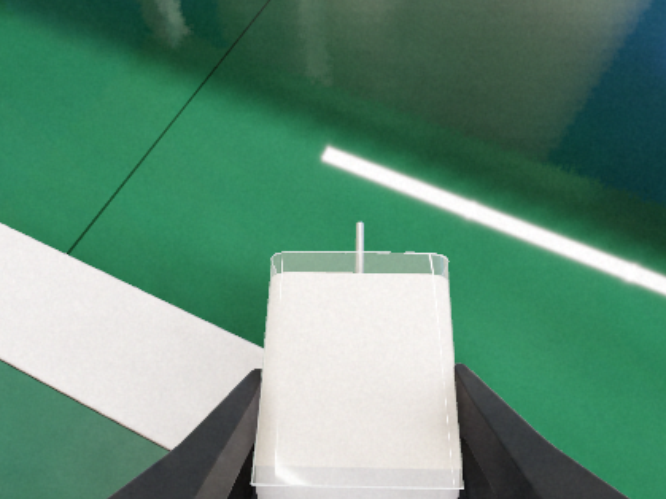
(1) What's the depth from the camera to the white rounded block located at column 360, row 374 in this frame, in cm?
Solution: 10.0 cm.
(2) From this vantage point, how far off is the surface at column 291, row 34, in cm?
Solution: 23.8 cm from the camera.
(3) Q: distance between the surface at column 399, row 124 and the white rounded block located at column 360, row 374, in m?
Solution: Estimated: 0.142 m.
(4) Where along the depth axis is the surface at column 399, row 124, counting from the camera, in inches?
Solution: Roughly 8.5 in from the viewpoint.
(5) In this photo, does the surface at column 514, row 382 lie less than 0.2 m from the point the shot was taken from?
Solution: Yes
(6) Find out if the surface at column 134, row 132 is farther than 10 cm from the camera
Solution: Yes
